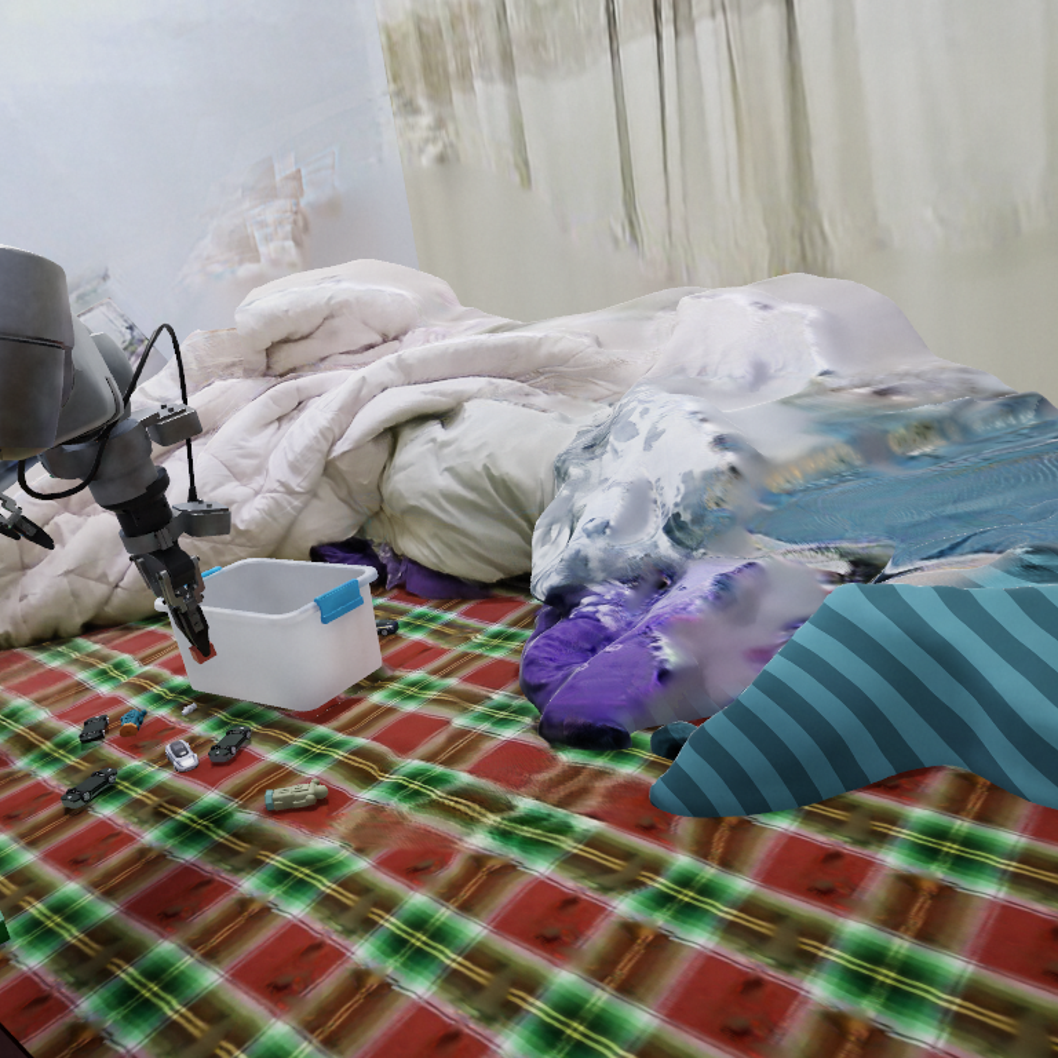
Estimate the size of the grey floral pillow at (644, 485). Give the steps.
True span ≈ 28.0 cm
Edge pixels: (531, 565), (716, 435)
Apparent span = √((716 - 531)² + (565 - 435)²) = 226 px
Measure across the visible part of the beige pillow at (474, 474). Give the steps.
True span ≈ 26.7 cm
Edge pixels: (440, 572), (501, 400)
Apparent span = √((501 - 440)² + (572 - 400)²) = 182 px
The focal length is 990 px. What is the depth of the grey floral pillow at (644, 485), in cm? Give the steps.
Depth = focal length · true span / apparent span = 990 · 28.0 / 226 = 122.7 cm
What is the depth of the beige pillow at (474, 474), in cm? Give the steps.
Depth = focal length · true span / apparent span = 990 · 26.7 / 182 = 145.2 cm
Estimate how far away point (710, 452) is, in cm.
120.1
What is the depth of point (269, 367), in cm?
177.1
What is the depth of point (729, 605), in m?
1.13
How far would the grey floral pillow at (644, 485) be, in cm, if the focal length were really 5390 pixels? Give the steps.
Depth = focal length · true span / apparent span = 5390 · 28.0 / 226 = 667.8 cm
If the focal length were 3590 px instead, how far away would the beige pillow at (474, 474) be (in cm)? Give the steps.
Depth = focal length · true span / apparent span = 3590 · 26.7 / 182 = 526.7 cm
